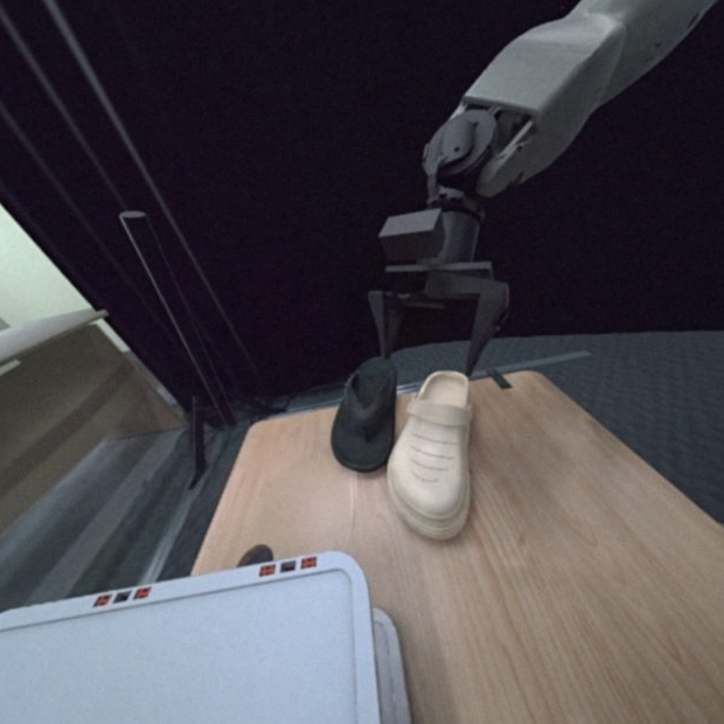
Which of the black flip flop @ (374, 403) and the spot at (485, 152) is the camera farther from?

the black flip flop @ (374, 403)

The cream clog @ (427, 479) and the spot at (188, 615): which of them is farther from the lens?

the cream clog @ (427, 479)

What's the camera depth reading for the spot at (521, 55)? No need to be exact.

~0.22 m

